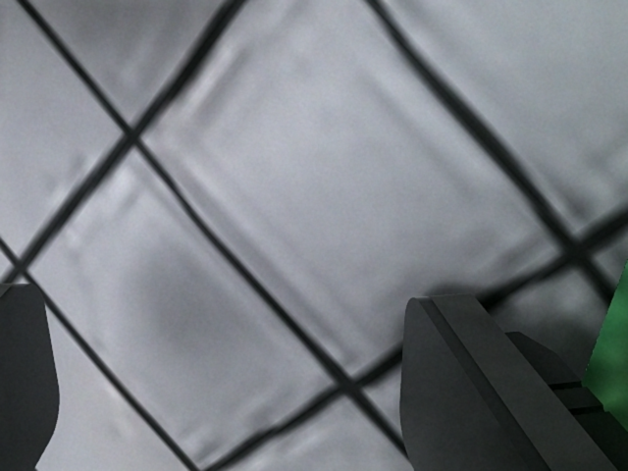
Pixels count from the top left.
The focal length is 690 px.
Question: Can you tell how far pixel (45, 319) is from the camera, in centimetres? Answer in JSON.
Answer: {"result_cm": 8.7}

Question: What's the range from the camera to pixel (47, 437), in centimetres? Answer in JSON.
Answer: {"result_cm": 8.8}

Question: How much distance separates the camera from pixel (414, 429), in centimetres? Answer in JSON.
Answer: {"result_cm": 8.3}

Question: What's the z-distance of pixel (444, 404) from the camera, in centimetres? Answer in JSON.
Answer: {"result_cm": 7.1}

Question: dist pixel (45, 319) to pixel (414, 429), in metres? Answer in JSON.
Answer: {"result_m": 0.048}

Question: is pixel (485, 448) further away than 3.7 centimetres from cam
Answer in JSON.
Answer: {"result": true}

